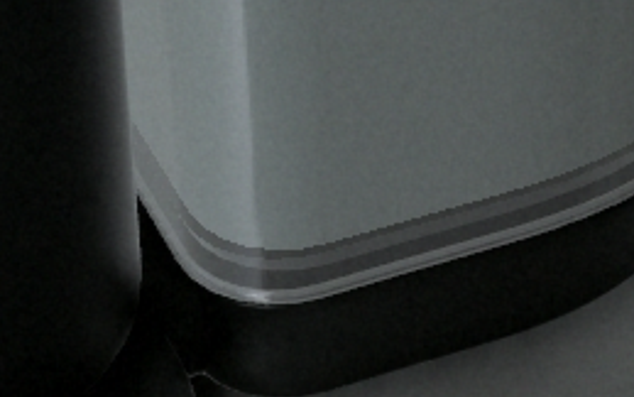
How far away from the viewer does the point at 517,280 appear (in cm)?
29.9

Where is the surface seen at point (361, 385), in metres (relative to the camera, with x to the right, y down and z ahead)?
(0.005, 0.022, 0.299)

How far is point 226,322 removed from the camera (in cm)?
29.0

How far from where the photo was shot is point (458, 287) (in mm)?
295

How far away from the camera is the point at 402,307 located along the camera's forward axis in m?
0.294

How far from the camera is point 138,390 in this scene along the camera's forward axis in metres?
0.283

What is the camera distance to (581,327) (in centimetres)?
30.7

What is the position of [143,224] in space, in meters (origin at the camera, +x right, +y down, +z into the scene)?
(-0.021, 0.003, 0.301)

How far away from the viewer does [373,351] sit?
0.970 ft

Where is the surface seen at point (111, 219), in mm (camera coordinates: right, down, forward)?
(-22, 2, 267)

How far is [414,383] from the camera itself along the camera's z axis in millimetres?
299

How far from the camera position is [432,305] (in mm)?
295
